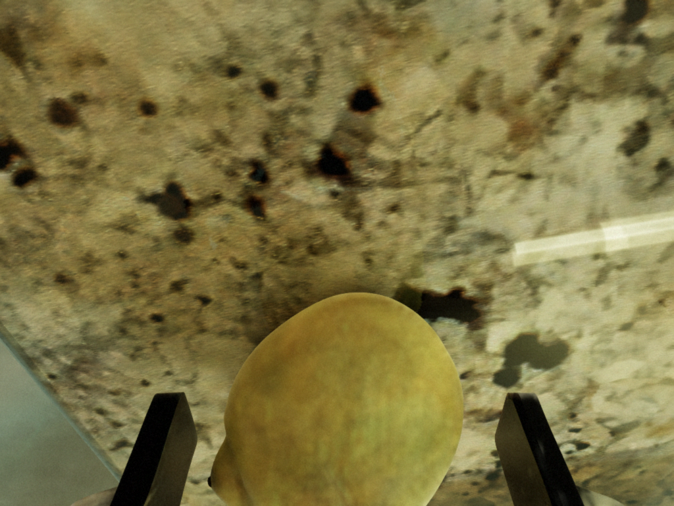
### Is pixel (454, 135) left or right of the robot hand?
right

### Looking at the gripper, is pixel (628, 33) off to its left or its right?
right

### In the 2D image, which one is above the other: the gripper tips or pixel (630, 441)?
the gripper tips

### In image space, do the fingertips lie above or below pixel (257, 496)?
above

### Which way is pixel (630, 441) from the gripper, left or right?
right

